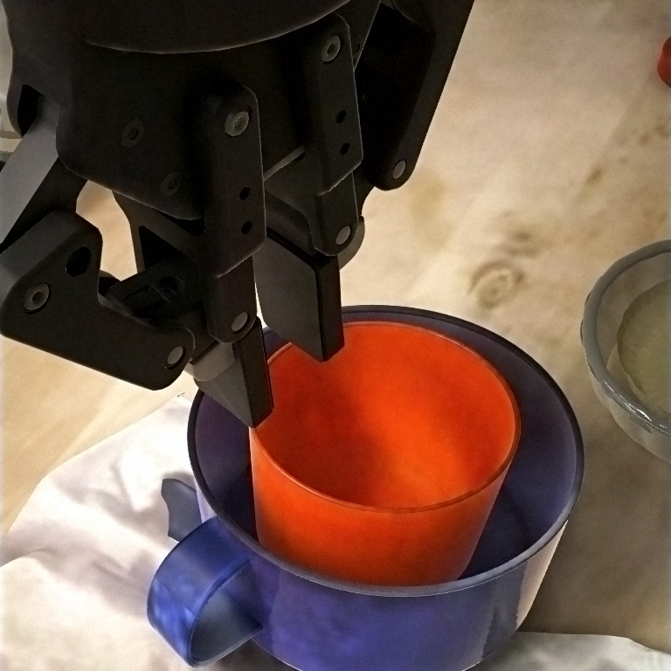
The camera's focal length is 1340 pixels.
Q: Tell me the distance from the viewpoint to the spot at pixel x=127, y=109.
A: 224 mm.
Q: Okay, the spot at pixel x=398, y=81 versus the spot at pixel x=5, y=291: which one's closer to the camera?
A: The spot at pixel x=5, y=291.
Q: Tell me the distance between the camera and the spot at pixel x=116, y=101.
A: 221 mm.
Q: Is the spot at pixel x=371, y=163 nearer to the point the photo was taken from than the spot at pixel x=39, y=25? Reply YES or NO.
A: NO.
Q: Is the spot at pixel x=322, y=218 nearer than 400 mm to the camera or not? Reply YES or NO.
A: YES.
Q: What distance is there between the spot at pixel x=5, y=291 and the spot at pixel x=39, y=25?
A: 44 mm.
